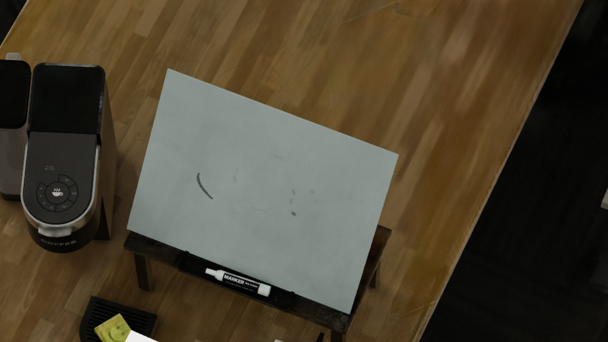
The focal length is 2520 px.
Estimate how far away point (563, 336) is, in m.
5.12
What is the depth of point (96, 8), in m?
4.56
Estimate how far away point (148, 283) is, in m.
4.31
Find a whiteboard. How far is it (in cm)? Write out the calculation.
Pixel: (232, 152)
Edge pixels: (144, 159), (371, 244)
Apparent size = √((371 − 144)² + (244 − 159)²) = 242 px
Real size ≈ 39.7 cm
Distance = focal length × real size ÷ apparent size = 2520 × 39.7 ÷ 242 = 413.4 cm
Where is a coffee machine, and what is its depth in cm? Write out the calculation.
Pixel: (66, 210)
Edge pixels: (52, 251), (68, 63)
Apparent size = √((68 − 52)² + (251 − 63)²) = 189 px
Real size ≈ 31.4 cm
Distance = focal length × real size ÷ apparent size = 2520 × 31.4 ÷ 189 = 418.7 cm
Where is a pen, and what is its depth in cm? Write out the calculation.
Pixel: (253, 285)
Edge pixels: (203, 269), (258, 288)
Apparent size = √((258 − 203)² + (288 − 269)²) = 58 px
Real size ≈ 9.8 cm
Distance = focal length × real size ÷ apparent size = 2520 × 9.8 ÷ 58 = 425.8 cm
